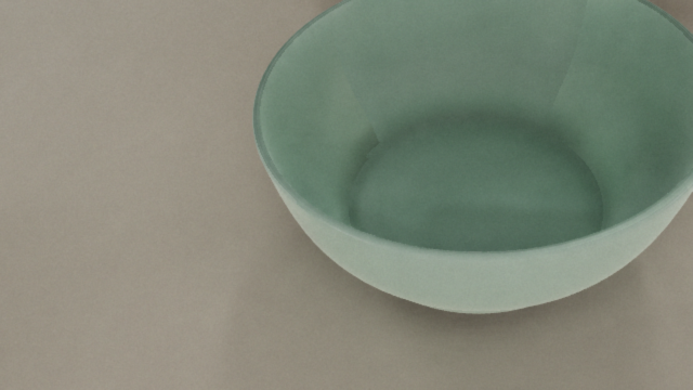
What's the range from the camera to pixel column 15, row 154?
about 28.7cm

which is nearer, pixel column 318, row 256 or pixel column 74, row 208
pixel column 318, row 256

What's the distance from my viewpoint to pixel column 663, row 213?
about 14.0cm

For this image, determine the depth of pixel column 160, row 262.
about 23.0cm

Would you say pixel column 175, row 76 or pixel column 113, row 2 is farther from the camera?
pixel column 113, row 2

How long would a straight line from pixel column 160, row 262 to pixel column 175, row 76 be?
about 11.9cm

